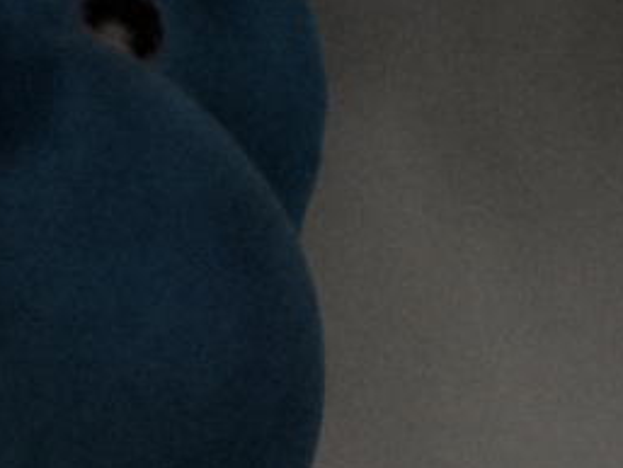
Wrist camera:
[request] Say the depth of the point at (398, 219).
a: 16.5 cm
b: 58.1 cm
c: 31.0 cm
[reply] a
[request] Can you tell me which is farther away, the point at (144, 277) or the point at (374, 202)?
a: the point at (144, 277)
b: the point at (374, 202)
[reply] b
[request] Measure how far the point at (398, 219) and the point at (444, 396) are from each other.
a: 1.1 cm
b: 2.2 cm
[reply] b
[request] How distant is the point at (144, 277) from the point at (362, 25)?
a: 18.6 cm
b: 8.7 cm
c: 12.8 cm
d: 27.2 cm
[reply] b
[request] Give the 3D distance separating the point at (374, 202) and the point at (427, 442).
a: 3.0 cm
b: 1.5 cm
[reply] a
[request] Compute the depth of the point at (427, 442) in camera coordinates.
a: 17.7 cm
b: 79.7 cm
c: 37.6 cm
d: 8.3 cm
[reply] a
